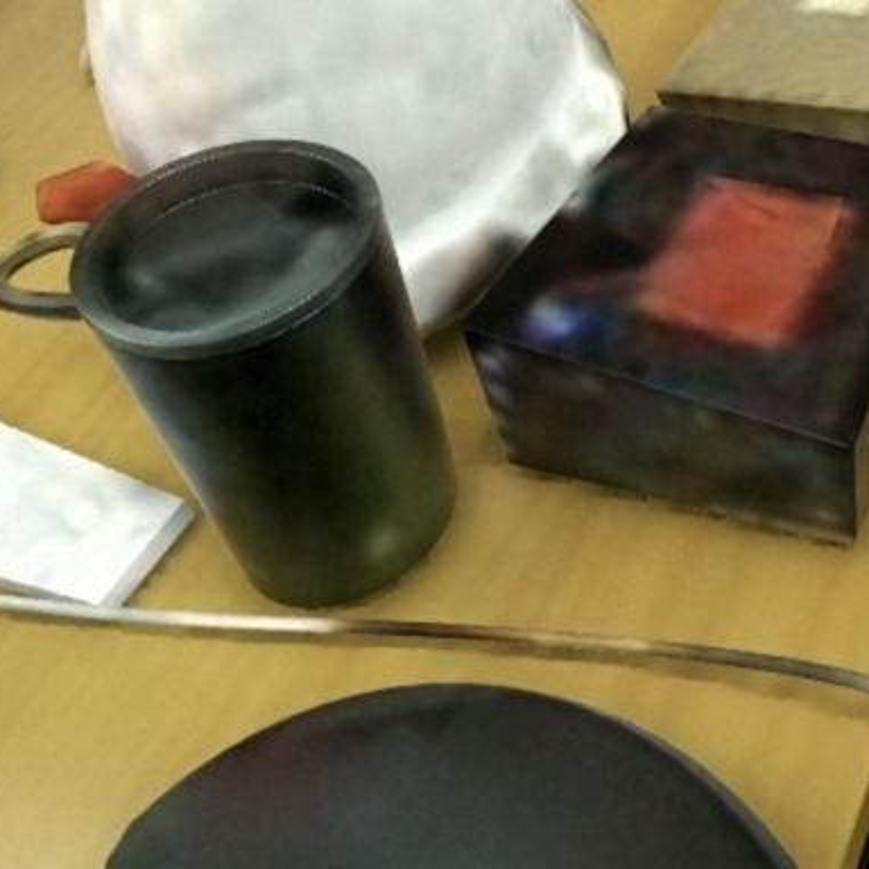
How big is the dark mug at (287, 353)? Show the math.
Actual span ≈ 13.6 cm
Opposite edges: (131, 185), (448, 526)
Span in the image = sqrt((448 - 131)^2 + (526 - 185)^2) = 466 px
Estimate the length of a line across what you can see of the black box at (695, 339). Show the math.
Actual span ≈ 12.5 cm
Opposite edges: (657, 499), (747, 122)
Span in the image = sqrt((747 - 657)^2 + (499 - 122)^2) = 388 px
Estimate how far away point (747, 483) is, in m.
0.353
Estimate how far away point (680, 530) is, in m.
0.376
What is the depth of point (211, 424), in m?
0.315
